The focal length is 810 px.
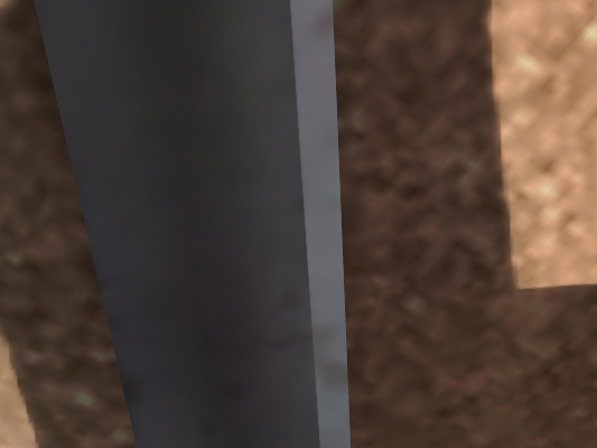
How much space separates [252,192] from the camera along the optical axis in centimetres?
7.6

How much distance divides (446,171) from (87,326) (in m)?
0.057

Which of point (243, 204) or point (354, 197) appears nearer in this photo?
point (243, 204)

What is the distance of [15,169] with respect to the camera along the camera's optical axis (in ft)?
0.346

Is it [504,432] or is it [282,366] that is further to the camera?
[504,432]

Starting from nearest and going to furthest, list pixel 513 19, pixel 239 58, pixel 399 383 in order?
pixel 239 58, pixel 513 19, pixel 399 383

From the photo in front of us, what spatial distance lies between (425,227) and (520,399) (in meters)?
0.037

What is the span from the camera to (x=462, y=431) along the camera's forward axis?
0.435ft

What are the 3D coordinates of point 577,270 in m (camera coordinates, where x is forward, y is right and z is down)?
(0.116, 0.040, 0.007)

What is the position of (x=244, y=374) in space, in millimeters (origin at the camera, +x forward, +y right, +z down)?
(87, -6, 16)

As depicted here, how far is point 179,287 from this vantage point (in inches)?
3.19

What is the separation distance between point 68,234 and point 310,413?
0.044 meters

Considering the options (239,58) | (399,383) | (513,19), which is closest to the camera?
(239,58)

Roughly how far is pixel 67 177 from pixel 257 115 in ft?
0.143

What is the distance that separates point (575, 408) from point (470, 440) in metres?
0.018

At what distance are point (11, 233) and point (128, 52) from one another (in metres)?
0.051

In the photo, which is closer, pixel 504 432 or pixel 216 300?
pixel 216 300

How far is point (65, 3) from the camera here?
6.7 cm

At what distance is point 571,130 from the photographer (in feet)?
0.342

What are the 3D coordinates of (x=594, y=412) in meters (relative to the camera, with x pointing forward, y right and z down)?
(0.131, 0.048, 0.031)

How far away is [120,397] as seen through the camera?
0.126m

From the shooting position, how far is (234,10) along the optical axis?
0.219ft

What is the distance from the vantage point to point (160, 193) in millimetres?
76
